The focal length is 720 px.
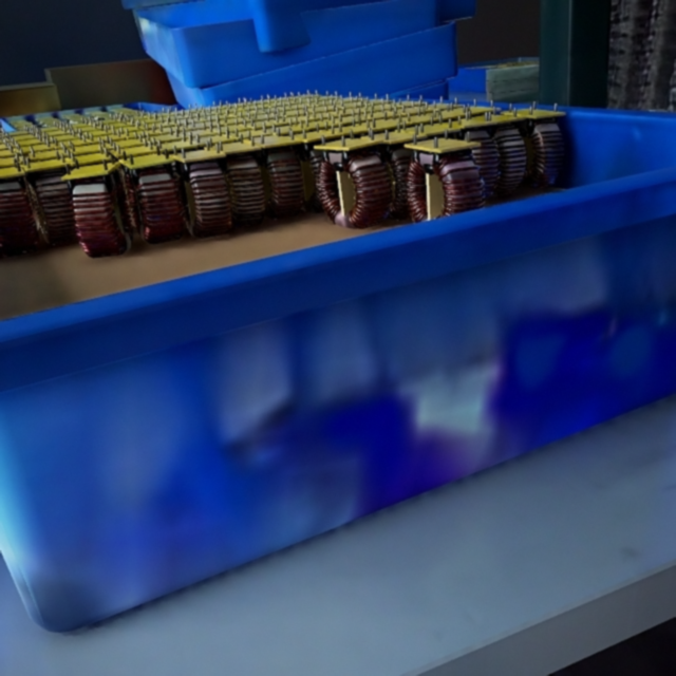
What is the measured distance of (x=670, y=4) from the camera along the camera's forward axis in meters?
0.784

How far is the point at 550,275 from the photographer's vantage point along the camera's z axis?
0.190 metres

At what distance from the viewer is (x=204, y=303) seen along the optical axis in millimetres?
135

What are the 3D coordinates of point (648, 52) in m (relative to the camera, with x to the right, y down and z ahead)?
(0.347, -0.319, 0.809)

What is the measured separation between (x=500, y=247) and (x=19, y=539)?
120mm

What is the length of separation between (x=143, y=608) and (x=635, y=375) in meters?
0.156

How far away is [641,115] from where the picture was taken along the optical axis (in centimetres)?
29.8

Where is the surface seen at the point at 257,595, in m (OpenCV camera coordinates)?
(-0.019, 0.060, 0.170)

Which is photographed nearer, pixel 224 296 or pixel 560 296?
pixel 224 296

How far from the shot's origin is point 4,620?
0.169m

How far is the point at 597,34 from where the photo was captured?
0.548 metres

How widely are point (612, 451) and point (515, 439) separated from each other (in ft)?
0.099

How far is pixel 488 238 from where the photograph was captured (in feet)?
0.528

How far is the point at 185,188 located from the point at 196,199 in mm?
23

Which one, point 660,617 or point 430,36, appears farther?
point 430,36

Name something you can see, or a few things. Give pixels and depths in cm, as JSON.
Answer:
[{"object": "copper toroidal inductor", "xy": [149, 173], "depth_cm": 29.2}, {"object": "empty blue tray", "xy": [212, 55], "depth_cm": 56.2}]

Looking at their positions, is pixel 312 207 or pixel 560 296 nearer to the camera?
pixel 560 296

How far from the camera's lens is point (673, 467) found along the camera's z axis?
0.203 m
